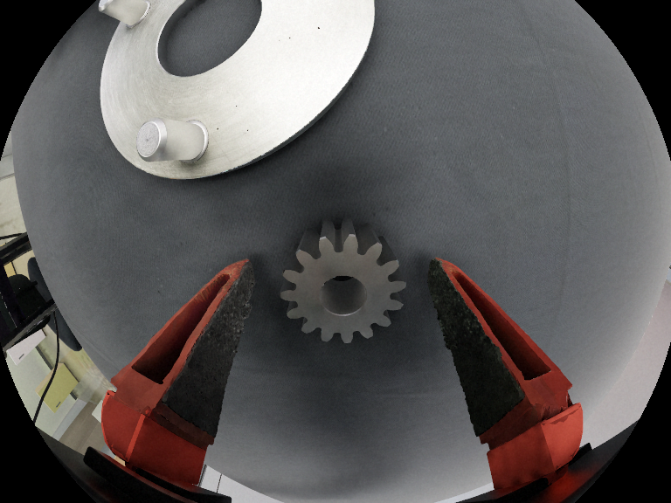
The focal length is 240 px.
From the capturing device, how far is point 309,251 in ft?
0.24

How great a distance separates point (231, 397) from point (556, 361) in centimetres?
28.3

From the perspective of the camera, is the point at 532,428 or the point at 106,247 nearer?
the point at 532,428

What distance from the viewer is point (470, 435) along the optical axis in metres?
0.18

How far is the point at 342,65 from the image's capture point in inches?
2.59

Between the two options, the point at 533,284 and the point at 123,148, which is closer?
the point at 123,148

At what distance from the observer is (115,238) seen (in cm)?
9.6

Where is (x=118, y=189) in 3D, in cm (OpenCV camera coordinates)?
(-11.5, -3.3, 8.7)

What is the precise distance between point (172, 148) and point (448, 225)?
108 mm

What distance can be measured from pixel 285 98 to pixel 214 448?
0.33 meters

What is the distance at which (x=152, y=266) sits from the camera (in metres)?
0.10

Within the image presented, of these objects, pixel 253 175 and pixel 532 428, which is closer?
pixel 532 428

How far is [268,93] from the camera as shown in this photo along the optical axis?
69 mm

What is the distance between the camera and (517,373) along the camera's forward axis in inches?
1.36

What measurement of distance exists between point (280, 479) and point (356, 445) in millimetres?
186

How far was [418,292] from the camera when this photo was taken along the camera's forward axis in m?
0.11

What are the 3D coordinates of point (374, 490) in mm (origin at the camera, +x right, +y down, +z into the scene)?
(64, 394, 250)
